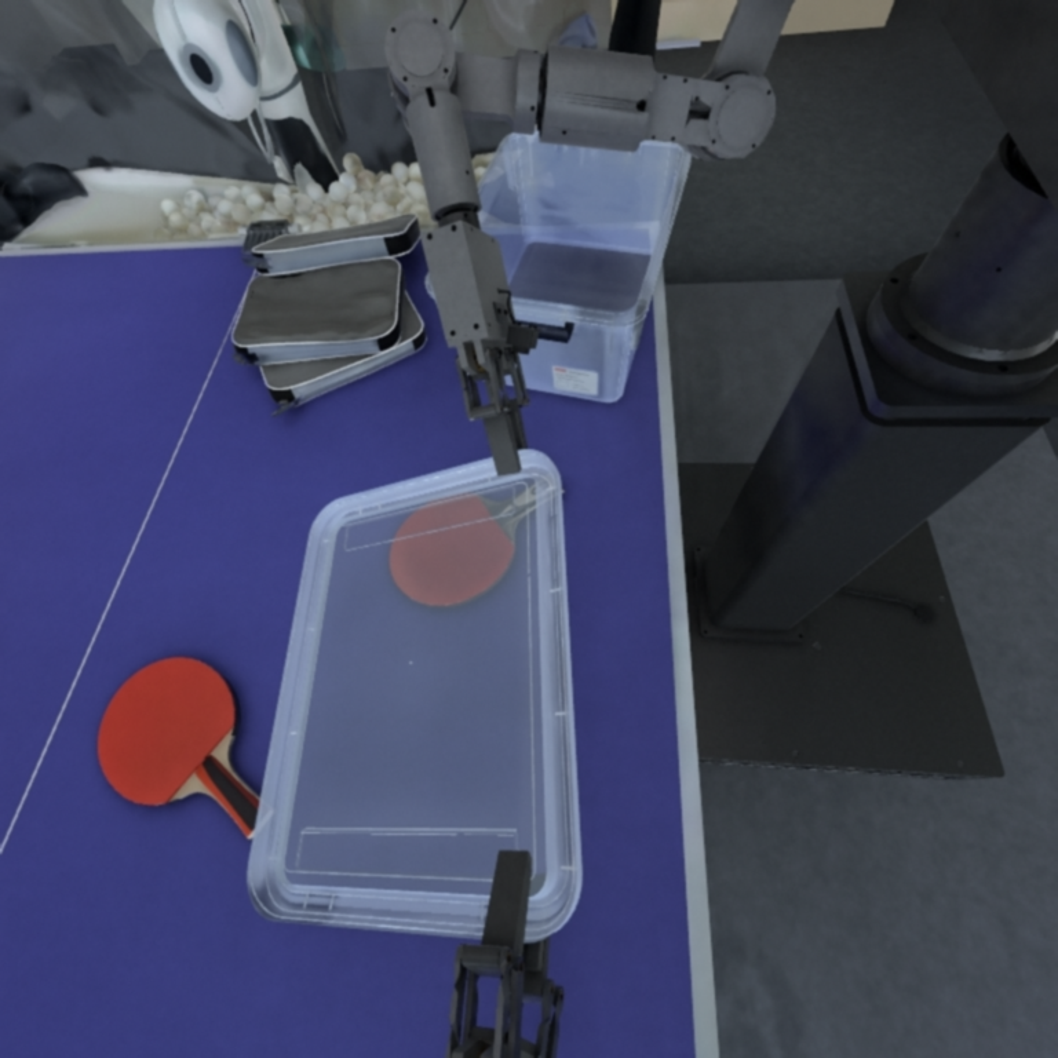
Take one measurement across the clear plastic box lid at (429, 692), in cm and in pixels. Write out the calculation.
True span ≈ 40.4 cm
Opposite edges: (409, 932), (448, 468)
Apparent span = √((448 − 409)² + (932 − 468)²) = 466 px
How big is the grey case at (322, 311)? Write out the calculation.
True span ≈ 27.2 cm
Opposite edges: (237, 320), (403, 303)
Apparent span = √((403 − 237)² + (320 − 303)²) = 167 px
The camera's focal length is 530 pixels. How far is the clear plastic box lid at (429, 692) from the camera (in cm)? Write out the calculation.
Distance from the camera = focal length × true span ÷ apparent span = 530 × 40.4 ÷ 466 = 45.9 cm
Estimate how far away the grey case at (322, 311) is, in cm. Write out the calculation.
Distance from the camera = focal length × true span ÷ apparent span = 530 × 27.2 ÷ 167 = 86.3 cm
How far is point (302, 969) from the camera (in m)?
0.51
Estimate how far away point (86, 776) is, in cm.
61.3
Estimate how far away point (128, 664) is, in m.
0.67
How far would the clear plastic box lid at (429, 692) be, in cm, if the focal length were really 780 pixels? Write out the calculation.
Distance from the camera = focal length × true span ÷ apparent span = 780 × 40.4 ÷ 466 = 67.6 cm
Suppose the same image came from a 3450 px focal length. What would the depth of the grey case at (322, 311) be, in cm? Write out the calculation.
Distance from the camera = focal length × true span ÷ apparent span = 3450 × 27.2 ÷ 167 = 561.9 cm
